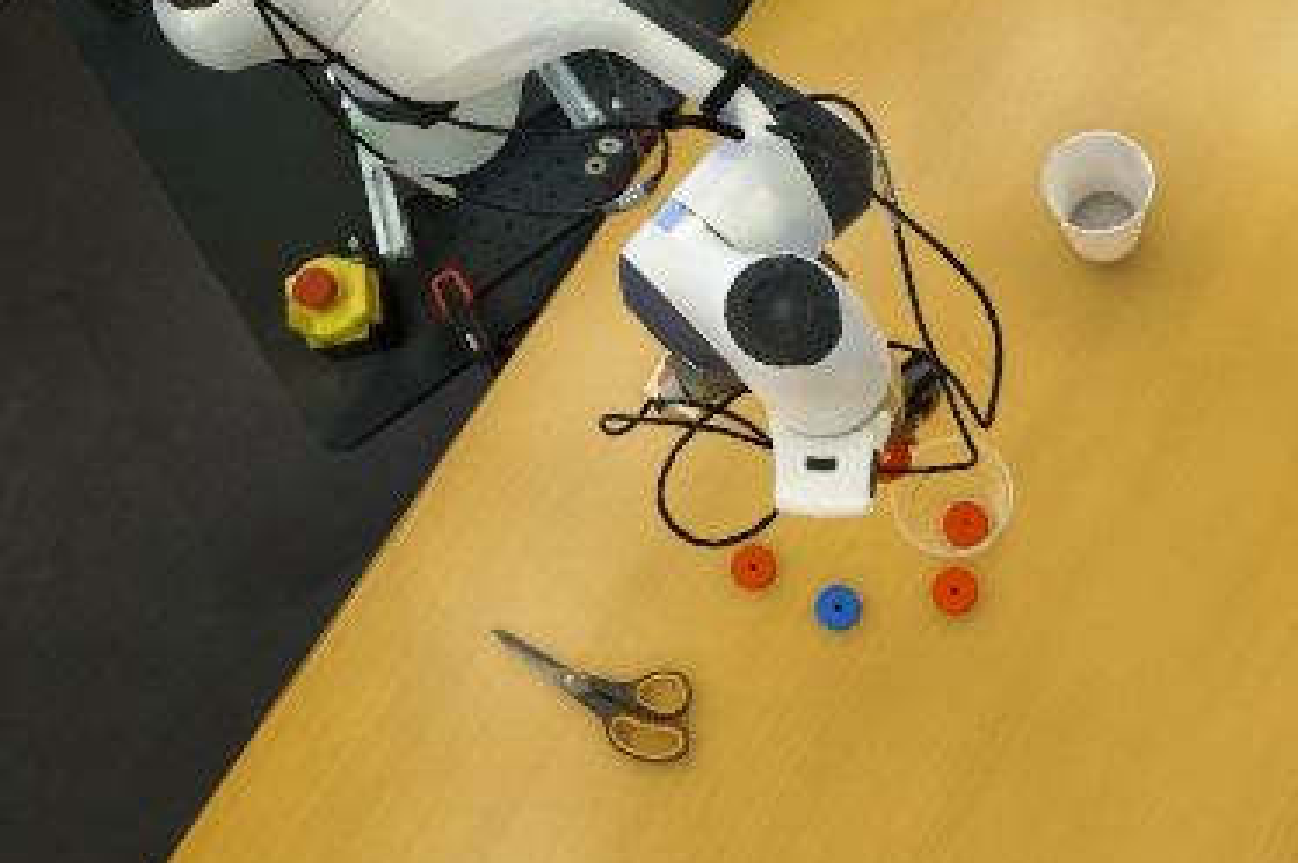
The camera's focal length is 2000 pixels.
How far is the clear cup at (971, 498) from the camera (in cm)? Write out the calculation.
True span ~ 9.5 cm
Opposite edges: (905, 534), (1012, 477)
Span in pixels = sqrt((1012 - 905)**2 + (534 - 477)**2) = 121 px
Depth = focal length * true span / span in pixels = 2000 * 9.5 / 121 = 157.0 cm
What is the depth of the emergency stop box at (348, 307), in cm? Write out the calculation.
True span ~ 10.2 cm
Opposite edges: (289, 313), (399, 302)
Span in pixels = sqrt((399 - 289)**2 + (313 - 302)**2) = 111 px
Depth = focal length * true span / span in pixels = 2000 * 10.2 / 111 = 183.8 cm
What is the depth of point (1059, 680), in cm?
160.8
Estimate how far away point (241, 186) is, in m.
1.972
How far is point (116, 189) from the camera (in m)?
3.053
